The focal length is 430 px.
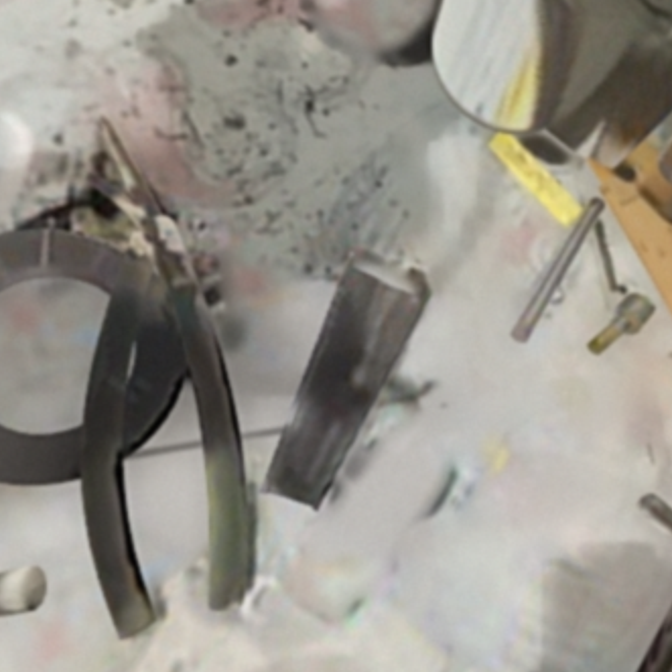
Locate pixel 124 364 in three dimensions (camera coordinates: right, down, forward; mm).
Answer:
(-69, 15, 158)

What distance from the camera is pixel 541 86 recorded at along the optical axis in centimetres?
17.5

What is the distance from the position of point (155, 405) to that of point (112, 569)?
0.182 ft

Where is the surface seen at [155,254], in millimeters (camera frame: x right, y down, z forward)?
(-62, -23, 173)

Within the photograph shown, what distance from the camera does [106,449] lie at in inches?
5.73

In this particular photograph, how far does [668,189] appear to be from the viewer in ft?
0.658

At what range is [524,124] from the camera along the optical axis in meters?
0.193

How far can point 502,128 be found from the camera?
0.650 ft

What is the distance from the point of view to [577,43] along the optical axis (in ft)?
0.519

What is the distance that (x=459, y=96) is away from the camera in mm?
196

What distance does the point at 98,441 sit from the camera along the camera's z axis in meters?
0.145
